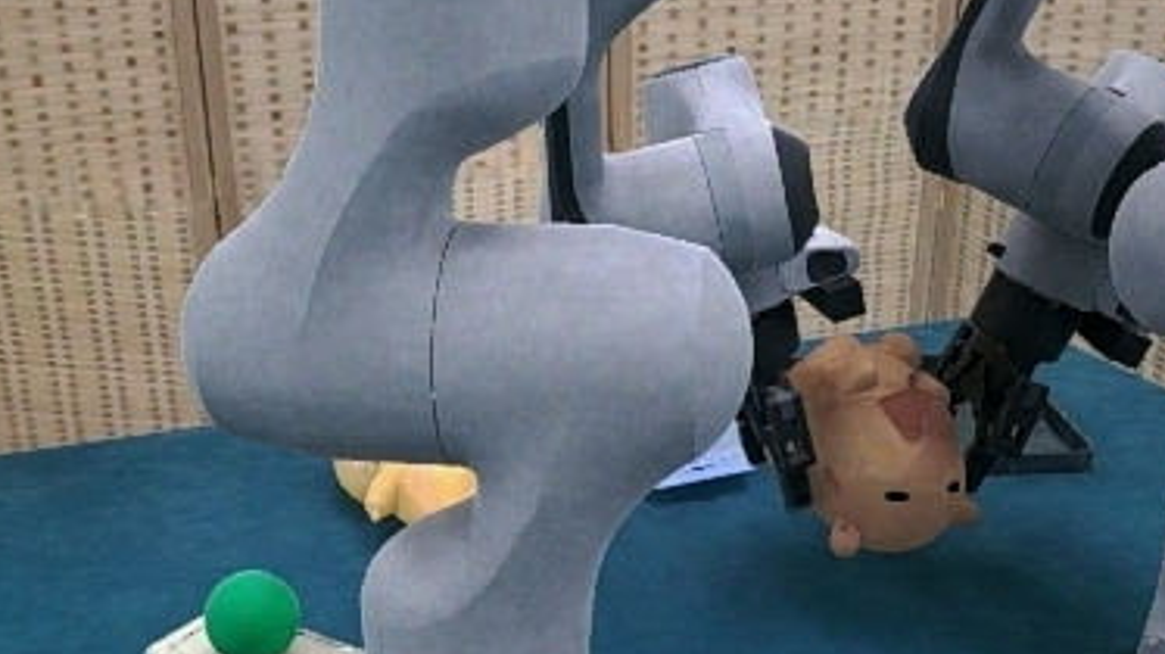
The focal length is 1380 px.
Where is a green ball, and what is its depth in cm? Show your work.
Position in the image: (247, 605)
Endpoints: (218, 652), (286, 583)
Apparent span = sqrt((286 - 218)**2 + (652 - 583)**2) = 97 px
Real span ~ 6.1 cm
Distance from the camera = focal length * real span / apparent span = 1380 * 6.1 / 97 = 86.8 cm
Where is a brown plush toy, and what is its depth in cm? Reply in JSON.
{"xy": [873, 437], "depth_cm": 101.0}
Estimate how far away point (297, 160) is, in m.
0.580
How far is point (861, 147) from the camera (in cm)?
189.2
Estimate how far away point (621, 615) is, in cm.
107.8
